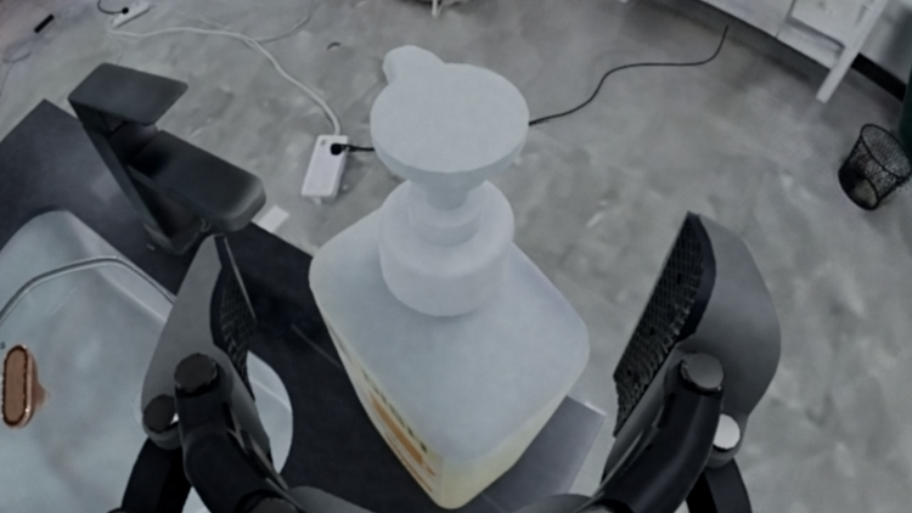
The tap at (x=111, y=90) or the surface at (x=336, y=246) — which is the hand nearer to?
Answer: surface at (x=336, y=246)
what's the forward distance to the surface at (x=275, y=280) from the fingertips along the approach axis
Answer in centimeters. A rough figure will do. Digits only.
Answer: 18
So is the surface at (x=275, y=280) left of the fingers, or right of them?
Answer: left
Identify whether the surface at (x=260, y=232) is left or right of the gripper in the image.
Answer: left
